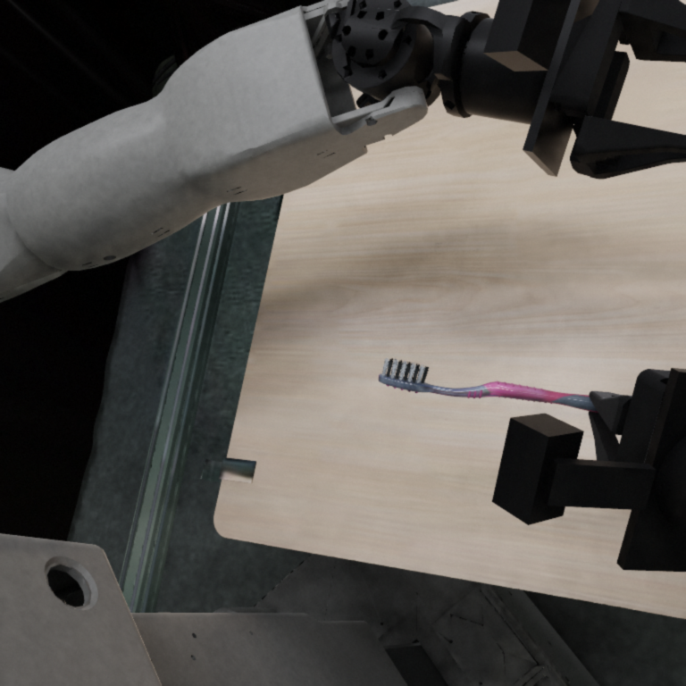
Q1. how far away is the spot at (x=621, y=0) from the spot at (x=26, y=71)
(in inches) Answer in JSON.
A1. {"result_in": 56.9}

Q2. Can you tell me whether the spot at (x=25, y=589) or the spot at (x=289, y=223) is closer to the camera? Answer in JSON.
A2. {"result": "spot at (x=25, y=589)"}

Q3. closer to camera: the spot at (x=327, y=291) or the spot at (x=26, y=71)? Answer in JSON.
A3. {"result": "spot at (x=327, y=291)"}

Q4. Which is at a greater distance from the camera, the spot at (x=462, y=433) or the spot at (x=621, y=0)? Answer in JSON.
A4. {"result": "spot at (x=462, y=433)"}

Q5. What's the z-distance of the spot at (x=673, y=175) from the camera, in inches? Answer in JSON.
A5. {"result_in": 22.3}

